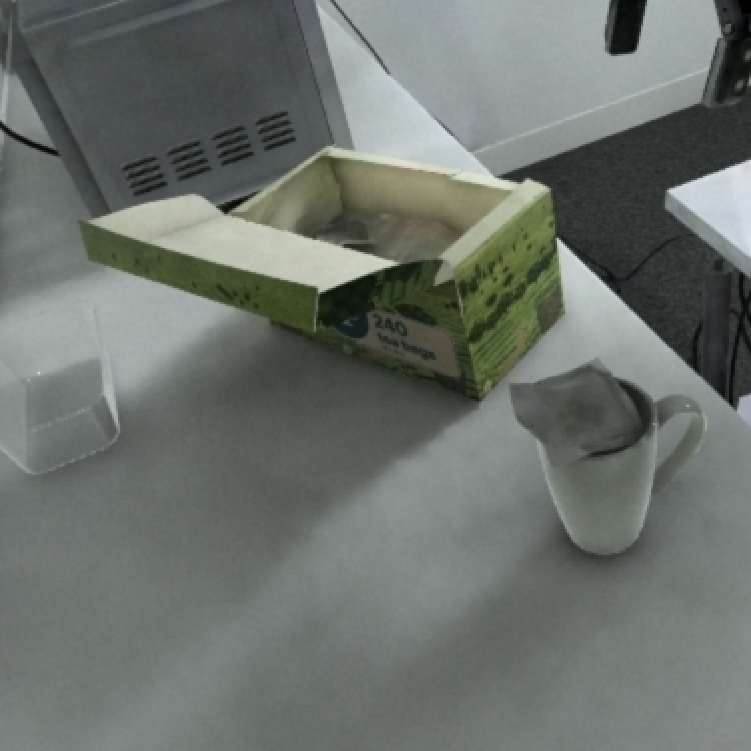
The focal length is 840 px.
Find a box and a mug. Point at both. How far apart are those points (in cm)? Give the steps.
Box: pixel (496, 286), depth: about 63.1 cm
Mug: pixel (590, 502), depth: about 49.2 cm
Difference across the image: about 15.2 cm
Depth difference = 63.1 - 49.2 = 13.9 cm
Straight-line distance = sqrt(difference across the image^2 + depth difference^2) = sqrt(15.2^2 + 13.9^2) = 20.6 cm
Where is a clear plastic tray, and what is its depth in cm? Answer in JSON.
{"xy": [62, 420], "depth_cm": 66.4}
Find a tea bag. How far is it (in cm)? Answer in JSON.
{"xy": [584, 394], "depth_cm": 49.0}
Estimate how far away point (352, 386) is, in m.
0.715
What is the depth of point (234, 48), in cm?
87.0
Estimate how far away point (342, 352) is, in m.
0.752
